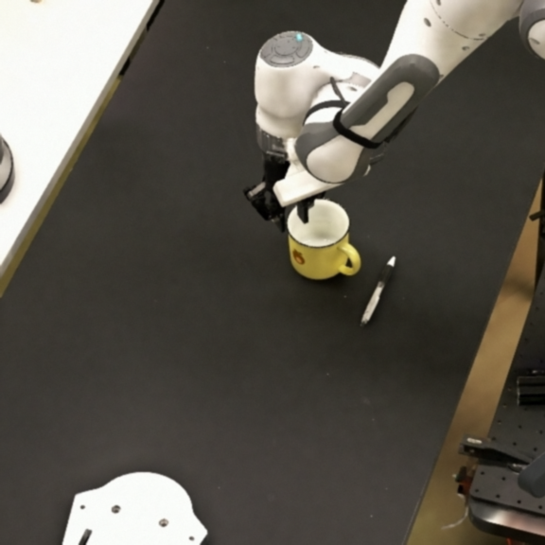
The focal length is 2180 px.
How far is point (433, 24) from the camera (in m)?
2.693
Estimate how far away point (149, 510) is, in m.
2.958
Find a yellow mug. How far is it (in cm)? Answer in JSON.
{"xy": [310, 258], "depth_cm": 319.1}
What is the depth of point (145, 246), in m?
3.279
